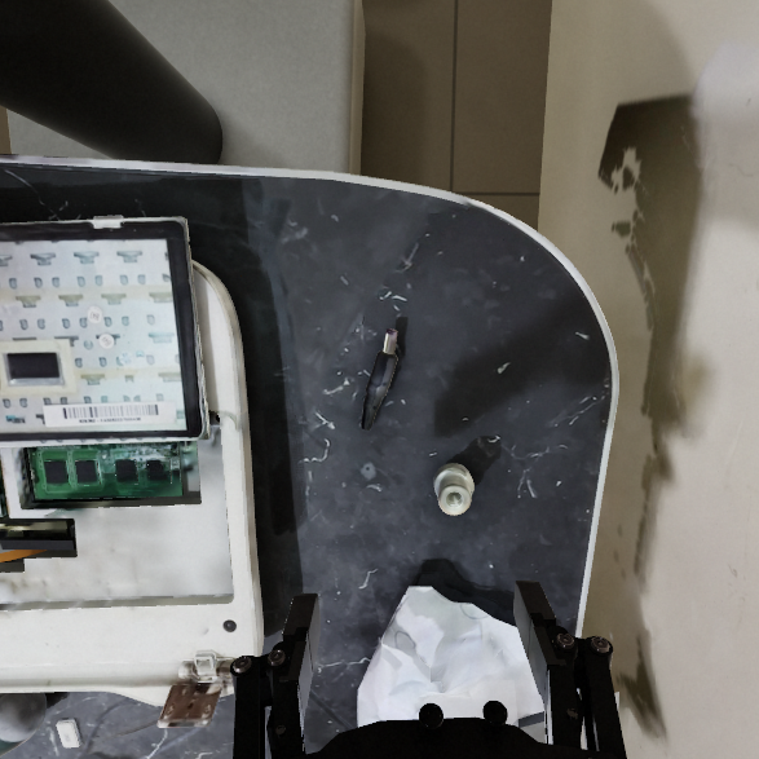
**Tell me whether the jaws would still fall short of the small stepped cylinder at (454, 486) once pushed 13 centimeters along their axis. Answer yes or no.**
No

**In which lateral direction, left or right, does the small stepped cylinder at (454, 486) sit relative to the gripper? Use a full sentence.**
Relative to my fingers, the small stepped cylinder at (454, 486) is on my right.

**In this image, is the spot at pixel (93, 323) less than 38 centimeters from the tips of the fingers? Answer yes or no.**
Yes

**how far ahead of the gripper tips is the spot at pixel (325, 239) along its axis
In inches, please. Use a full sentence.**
Ignoring sideways offset, the spot at pixel (325, 239) is ahead of the fingertips along the approach axis by 3.7 inches.

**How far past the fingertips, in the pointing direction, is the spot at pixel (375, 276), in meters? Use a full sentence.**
The spot at pixel (375, 276) lies ahead of the gripper tips, along the gripper axis, by 0.092 meters.

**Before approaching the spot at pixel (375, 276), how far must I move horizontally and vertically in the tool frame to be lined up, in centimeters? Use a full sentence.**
The sideways and vertical offset from the gripper's axis to the spot at pixel (375, 276) is 1.6 centimeters to the left and 10.9 centimeters up.

